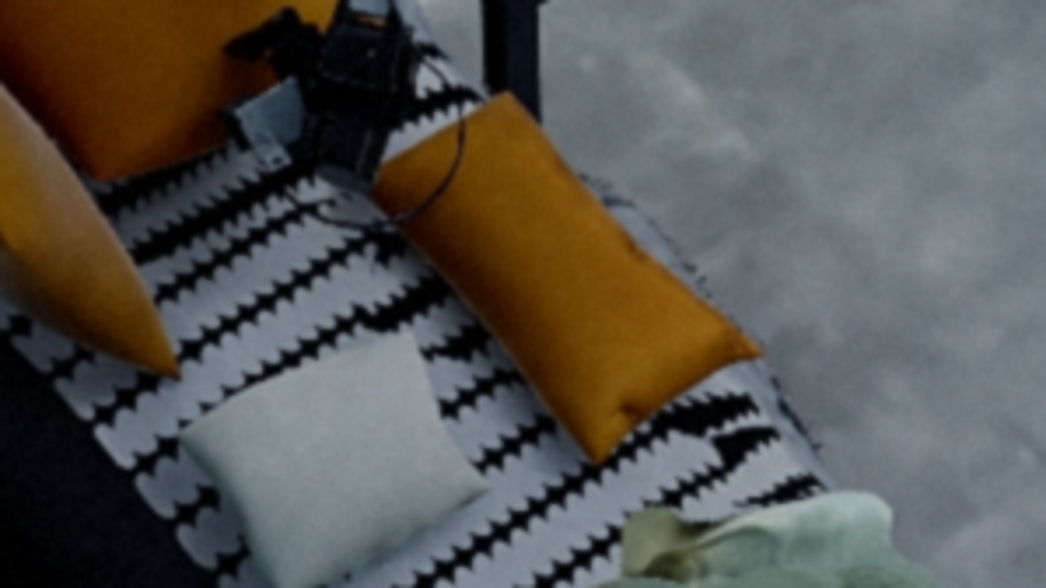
| camera range to the small white cushion at pixel x=351, y=442 | 4.4 meters. |
| the small white cushion at pixel x=351, y=442 physical width | 0.2 meters. |
